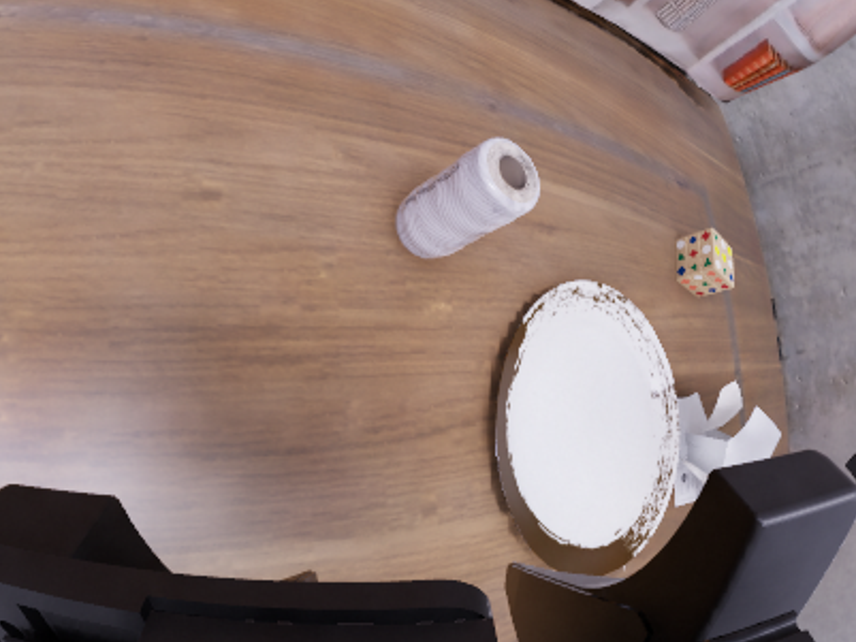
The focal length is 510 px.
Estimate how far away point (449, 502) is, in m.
0.339
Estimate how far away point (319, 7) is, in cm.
36.6
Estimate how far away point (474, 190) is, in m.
0.282
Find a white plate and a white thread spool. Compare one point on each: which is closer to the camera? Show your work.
White plate: pixel (617, 431), depth ≈ 44.0 cm
White thread spool: pixel (472, 188), depth ≈ 28.3 cm
Comparison: 28.3 < 44.0
Answer: white thread spool
